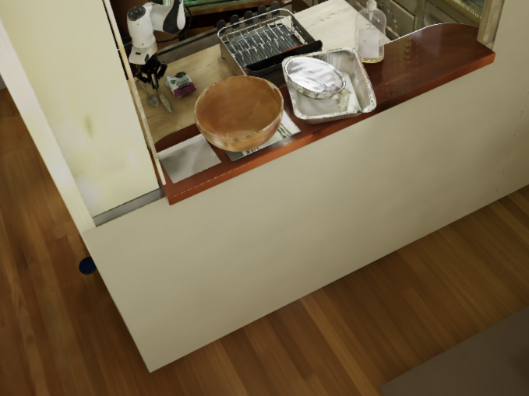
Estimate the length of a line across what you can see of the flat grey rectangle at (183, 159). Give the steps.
True size ≈ 16.5 cm
Opposite edges: (164, 168), (211, 147)
Size in the image = √((211 − 164)² + (168 − 147)²) = 51 px
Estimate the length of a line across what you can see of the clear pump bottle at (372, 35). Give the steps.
True size ≈ 10.1 cm
Opposite edges: (354, 34), (385, 36)
Size in the image = √((385 − 354)² + (36 − 34)²) = 31 px
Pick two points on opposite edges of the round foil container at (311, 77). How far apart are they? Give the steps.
True size ≈ 20.3 cm
Opposite edges: (285, 64), (339, 91)
Size in the image = √((339 − 285)² + (91 − 64)²) = 60 px
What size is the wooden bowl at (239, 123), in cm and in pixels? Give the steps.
True size ≈ 28.2 cm
Opposite edges: (194, 113), (282, 113)
Size in the image = 282 − 194 = 88 px
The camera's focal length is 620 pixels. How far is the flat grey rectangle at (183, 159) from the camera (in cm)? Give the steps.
Depth = focal length × true size / size in the image = 620 × 16.5 / 51 = 200.6 cm
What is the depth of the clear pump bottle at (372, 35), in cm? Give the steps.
Depth = focal length × true size / size in the image = 620 × 10.1 / 31 = 202.0 cm
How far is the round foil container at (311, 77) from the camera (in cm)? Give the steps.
Depth = focal length × true size / size in the image = 620 × 20.3 / 60 = 209.8 cm
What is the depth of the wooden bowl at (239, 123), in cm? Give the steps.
Depth = focal length × true size / size in the image = 620 × 28.2 / 88 = 198.7 cm
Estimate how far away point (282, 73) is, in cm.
228.7
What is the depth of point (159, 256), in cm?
214.0
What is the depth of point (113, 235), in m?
1.968
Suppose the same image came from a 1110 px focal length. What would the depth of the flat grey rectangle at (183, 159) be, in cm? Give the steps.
Depth = focal length × true size / size in the image = 1110 × 16.5 / 51 = 359.1 cm
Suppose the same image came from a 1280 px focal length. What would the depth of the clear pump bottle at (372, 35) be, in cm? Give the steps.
Depth = focal length × true size / size in the image = 1280 × 10.1 / 31 = 417.0 cm
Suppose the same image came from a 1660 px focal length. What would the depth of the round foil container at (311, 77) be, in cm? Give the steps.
Depth = focal length × true size / size in the image = 1660 × 20.3 / 60 = 561.6 cm
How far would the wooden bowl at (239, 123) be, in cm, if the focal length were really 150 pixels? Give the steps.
Depth = focal length × true size / size in the image = 150 × 28.2 / 88 = 48.1 cm
